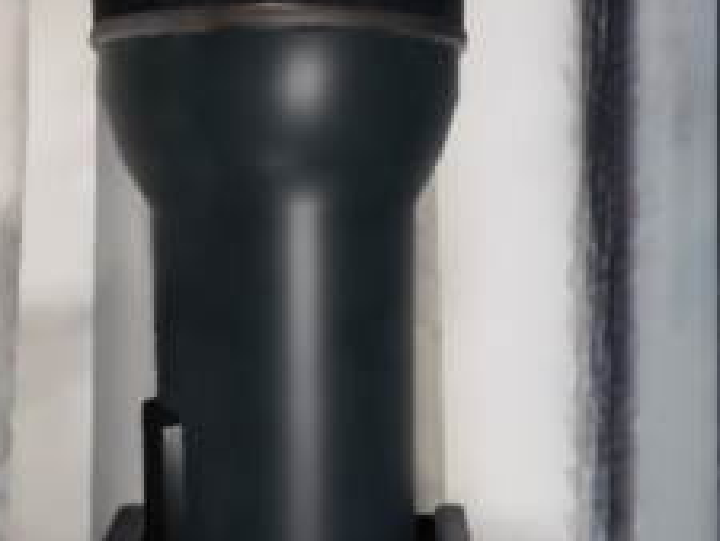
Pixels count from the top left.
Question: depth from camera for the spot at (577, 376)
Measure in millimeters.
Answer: 130mm.

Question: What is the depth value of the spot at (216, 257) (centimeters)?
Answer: 10.0cm.

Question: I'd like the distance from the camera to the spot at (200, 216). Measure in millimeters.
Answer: 100mm.

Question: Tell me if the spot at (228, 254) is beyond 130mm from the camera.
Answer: No.

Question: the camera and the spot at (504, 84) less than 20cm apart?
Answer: Yes.

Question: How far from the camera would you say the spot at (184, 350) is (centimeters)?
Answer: 10.4cm.

